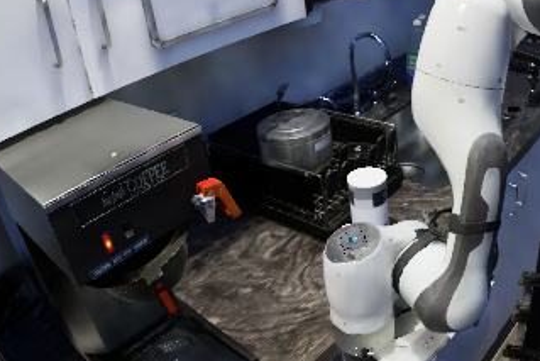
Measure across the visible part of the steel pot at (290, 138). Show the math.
True size ≈ 17.8 cm
Edges: (263, 118), (333, 155)
Size in pixels = √((333 - 263)² + (155 - 118)²) = 79 px
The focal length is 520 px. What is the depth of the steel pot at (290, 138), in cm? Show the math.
Distance from the camera = focal length · true size / size in pixels = 520 · 17.8 / 79 = 117.2 cm
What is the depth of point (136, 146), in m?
0.589
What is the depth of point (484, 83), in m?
0.549
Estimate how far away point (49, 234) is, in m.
0.531
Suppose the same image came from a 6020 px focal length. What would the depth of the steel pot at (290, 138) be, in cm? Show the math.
Distance from the camera = focal length · true size / size in pixels = 6020 · 17.8 / 79 = 1356.4 cm
